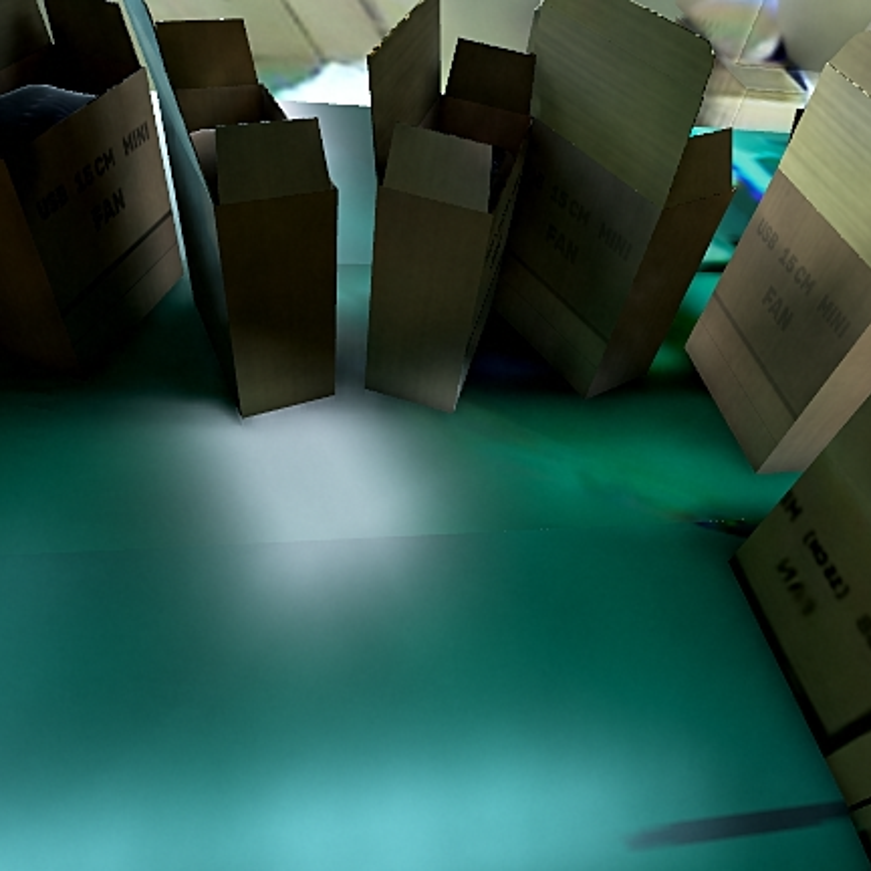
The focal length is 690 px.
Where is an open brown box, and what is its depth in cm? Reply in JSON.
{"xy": [234, 180], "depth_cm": 49.5}
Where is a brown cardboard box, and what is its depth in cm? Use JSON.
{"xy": [817, 265], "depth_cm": 61.0}
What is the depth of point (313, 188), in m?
0.524
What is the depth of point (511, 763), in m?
0.490
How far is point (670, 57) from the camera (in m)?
0.512
